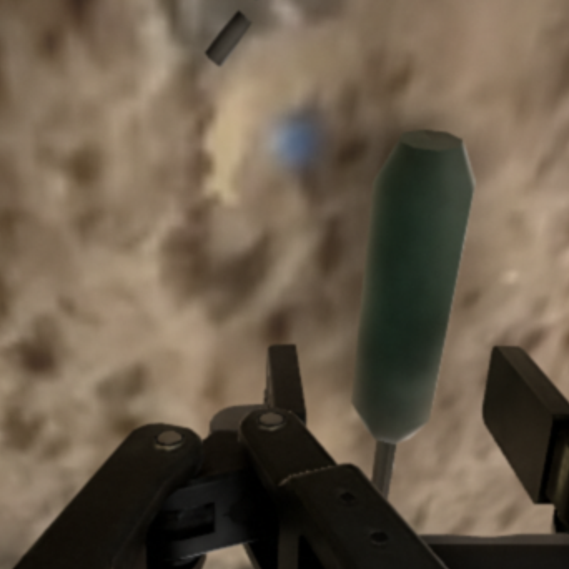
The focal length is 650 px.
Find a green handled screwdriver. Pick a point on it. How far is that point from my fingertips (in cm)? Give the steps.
Where the fingertips would meet: at (388, 374), depth ≈ 16.9 cm
Green handled screwdriver: at (415, 192), depth ≈ 15.3 cm
Ahead = object depth - fingertip depth = 15.3 - 16.9 = -1.6 cm
Right of the fingertips ≈ 0.4 cm
Down from the fingertips ≈ -4.4 cm
Straight-line distance = √(ahead² + right² + down²) = √((-1.6)² + 0.4² + (-4.4)²) = 4.7 cm
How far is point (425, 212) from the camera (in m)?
0.154
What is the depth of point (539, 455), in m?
0.135
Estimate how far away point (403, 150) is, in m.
0.154
